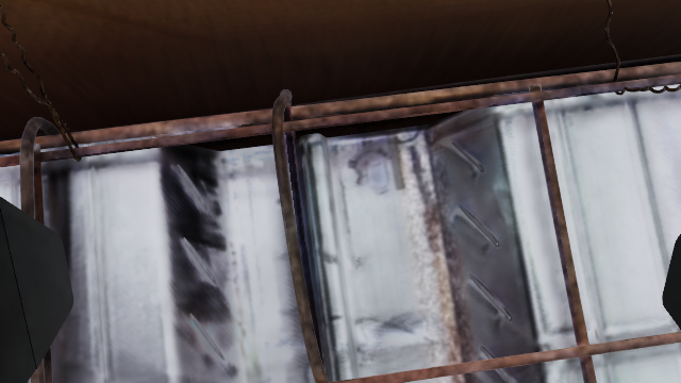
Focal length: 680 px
1. how much to nudge the hand left or right for the dark wire tie @ (x=57, y=117)
Roughly is fine. Don't use digits.
left: six inches
2. What advance is still needed to bring the fingertips level with the dark wire tie @ (x=57, y=117)? Roughly is fine. Don't use digits.
eleven inches
3. left or right to line up w/ the surface at (x=223, y=42)?
left
4. Along the approach axis only, how far from the fingertips to the surface at (x=180, y=331)? Roughly is fine. Don't use digits.
ten inches
5. For a straight-on approach to the surface at (x=112, y=316), what lateral and vertical repositioning does the gripper need first? Roughly is fine. Don't use digits.
left: five inches, down: seven inches
6. How far must the arm move sideways so the gripper is aligned with the surface at (x=180, y=331)? Roughly is fine. Don't use digits.
left: four inches
7. I'd like to know the vertical offset, gripper frame, from my fingers' line to the surface at (x=180, y=331). Roughly is fine. Don't use digits.
down: eight inches
